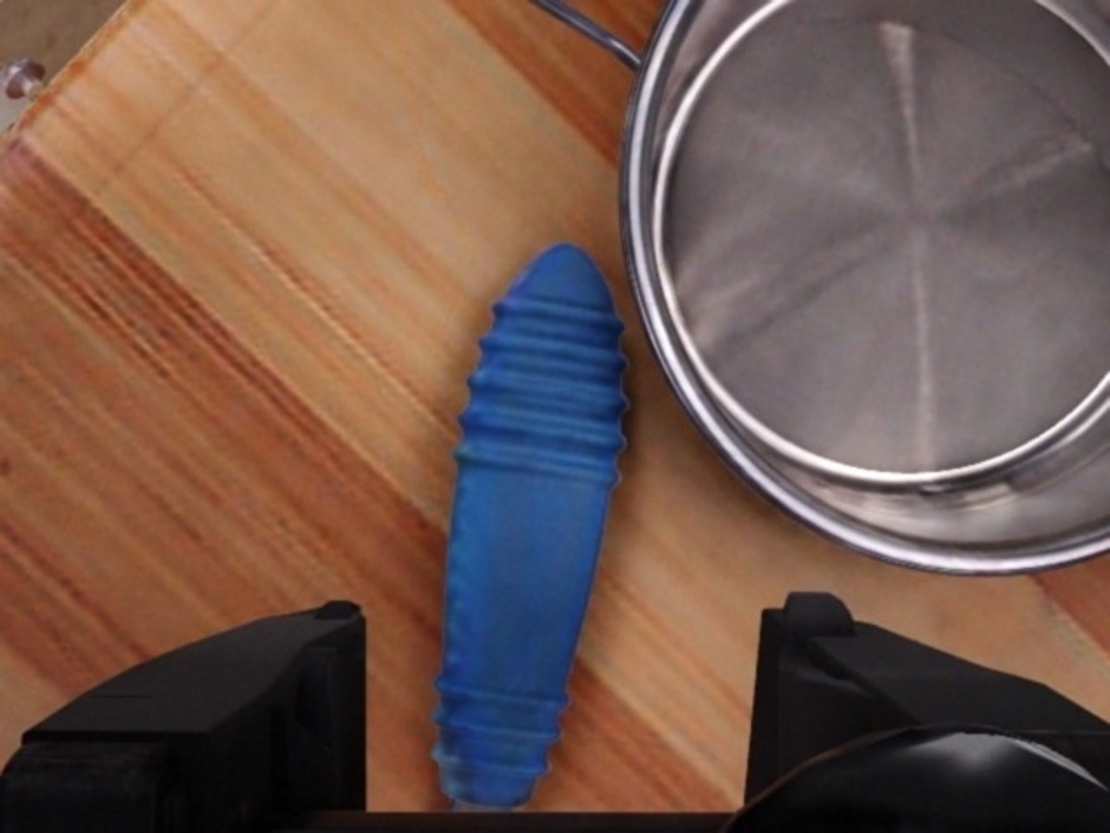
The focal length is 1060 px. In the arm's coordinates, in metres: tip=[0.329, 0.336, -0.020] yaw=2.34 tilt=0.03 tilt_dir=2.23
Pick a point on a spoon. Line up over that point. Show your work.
Spoon: pixel (557, 448)
Spot straight below the gripper: (557, 634)
Gap right in the image: about 0.000 m
Gap up in the image: about 0.027 m
Image right, in the arm's axes = (cos(yaw), sin(yaw)) = (cos(2.34), sin(2.34)) = (-0.696, 0.718)
Image up, in the arm's axes = (-sin(yaw), cos(yaw)) = (-0.718, -0.696)
Move = gap right * image right + gap up * image up = 0.000 * (-0.696, 0.718) + 0.027 * (-0.718, -0.696) = (-0.019, -0.019) m
Target = tip + move = (0.329, 0.336) + (-0.019, -0.019) = (0.310, 0.317) m
Distance to move = sqrt((-0.019)^2 + (-0.019)^2) = 0.027 m
Lined up before the move (within 0.02 m)? 0.027 >= 0.02, so no
